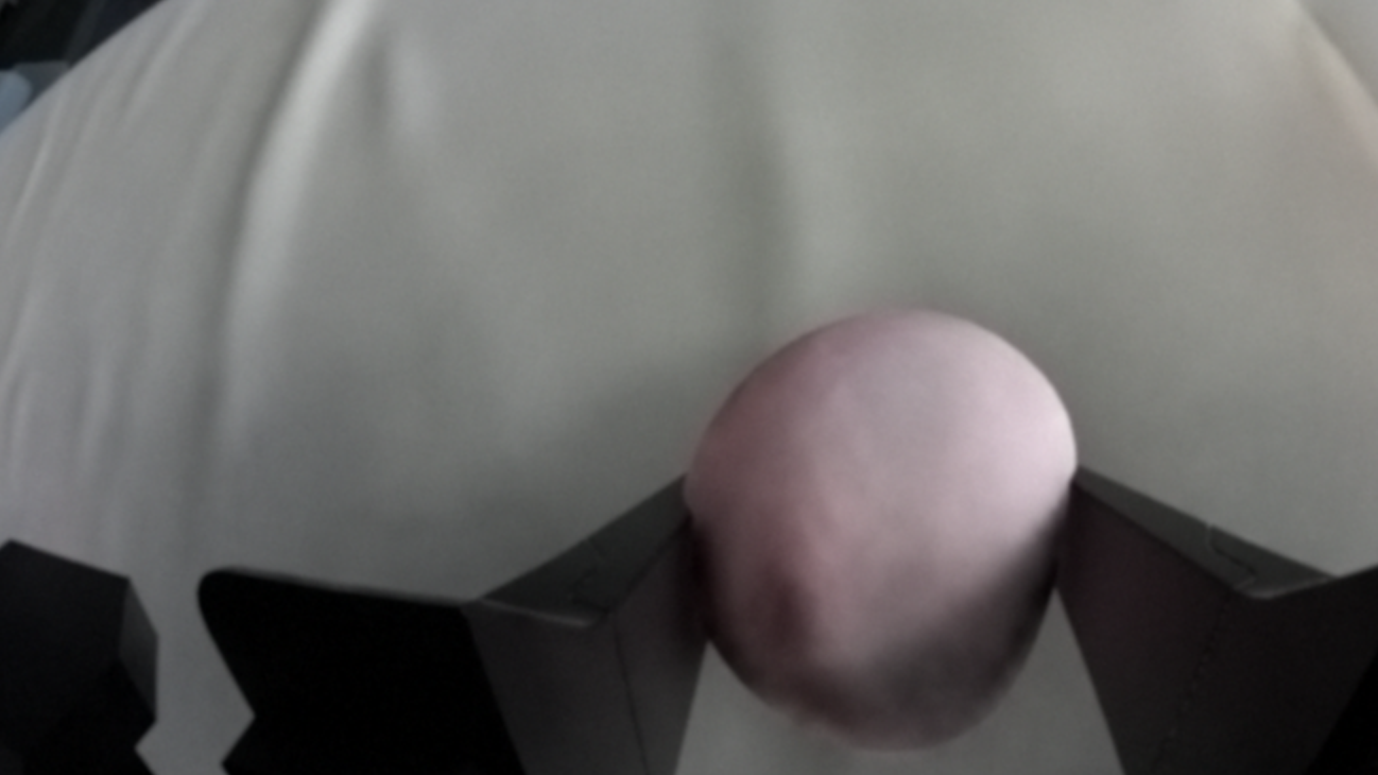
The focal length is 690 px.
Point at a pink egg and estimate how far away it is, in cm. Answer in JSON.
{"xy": [918, 580], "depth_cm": 7.7}
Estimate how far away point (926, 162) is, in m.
0.165
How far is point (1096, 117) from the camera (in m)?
0.167
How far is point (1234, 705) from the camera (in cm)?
5.6
